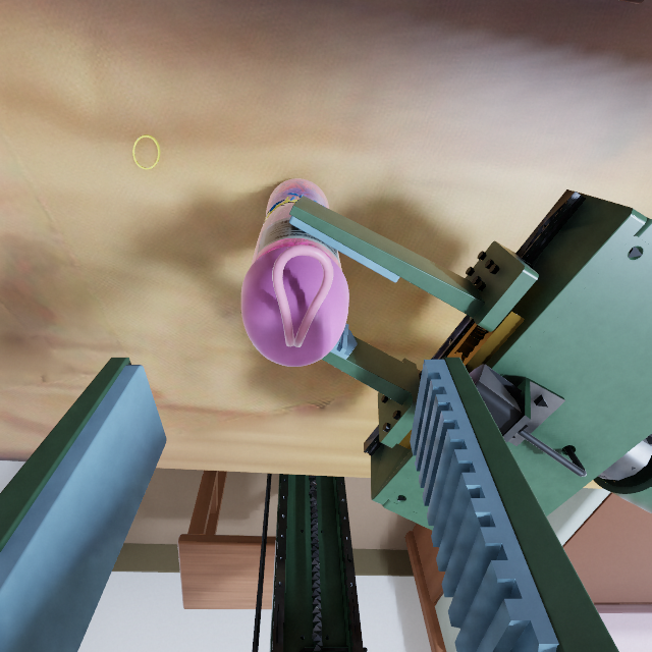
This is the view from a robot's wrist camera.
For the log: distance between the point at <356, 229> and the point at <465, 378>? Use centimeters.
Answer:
Around 9.2cm.
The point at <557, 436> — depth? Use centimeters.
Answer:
Close to 16.0cm.
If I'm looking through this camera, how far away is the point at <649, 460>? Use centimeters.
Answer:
The depth is 17.4cm.
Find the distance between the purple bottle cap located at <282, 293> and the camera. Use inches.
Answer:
I'd say 4.1in.
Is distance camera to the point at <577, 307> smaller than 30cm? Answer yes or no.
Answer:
Yes.
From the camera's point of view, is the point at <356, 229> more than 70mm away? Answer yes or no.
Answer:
Yes.
